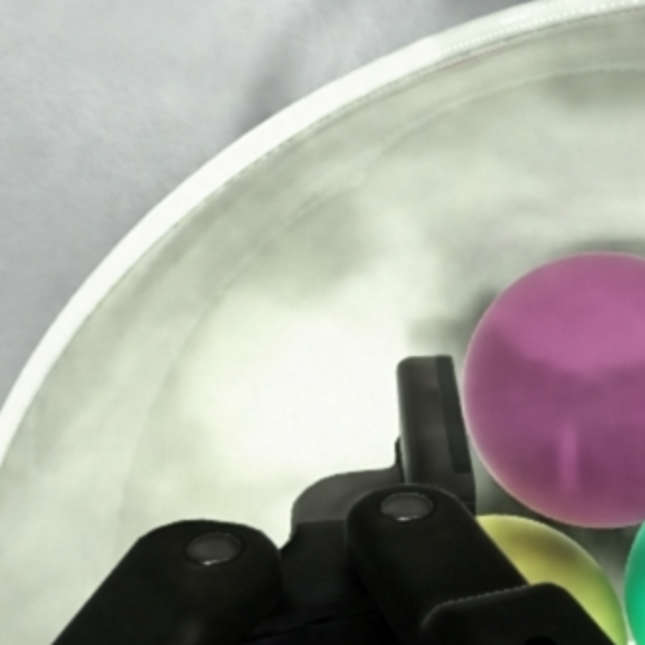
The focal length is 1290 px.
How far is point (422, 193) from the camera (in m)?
0.18
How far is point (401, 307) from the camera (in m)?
0.20
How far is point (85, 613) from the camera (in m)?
0.11
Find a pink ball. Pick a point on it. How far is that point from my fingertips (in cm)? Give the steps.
Where the fingertips would meet: at (622, 409), depth ≈ 17.1 cm
Pink ball: at (615, 430), depth ≈ 16.7 cm
Ahead = object depth - fingertip depth = 16.7 - 17.1 = -0.4 cm
Right of the fingertips ≈ -0.2 cm
Down from the fingertips ≈ 0.3 cm
Total distance = √(ahead² + right² + down²) = √((-0.4)² + (-0.2)² + 0.3²) = 0.5 cm
